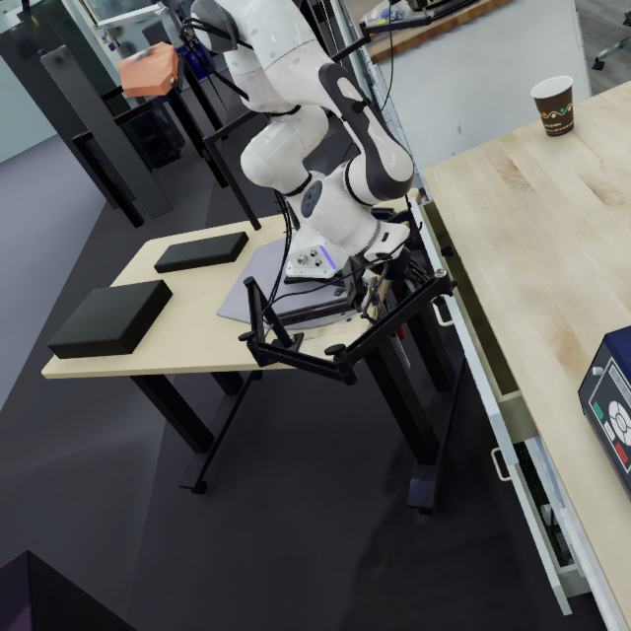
What's the z-distance of the brown cup @ (556, 116) from the camera? Answer in m. Roughly is fine. Reply in plain English.
Answer:
I'd say 1.4 m.
I'm trying to figure out if the spot at (388, 567) or the spot at (305, 128) is closer to the camera. Which? Reply in plain English.
Answer:
Pretty sure it's the spot at (305, 128).
depth from camera for the spot at (300, 360)
Answer in m. Roughly is fine. Reply in plain English.
Answer:
Depth: 1.0 m.
How far does the spot at (558, 414) lie from the point of view of this shot? Answer in m. Roughly is fine. Reply in plain English.
Answer:
Roughly 0.9 m.
From this vantage point, how far off is the spot at (417, 332)? Answer in m. Roughly is fine. Reply in plain English.
Answer:
1.9 m or so.
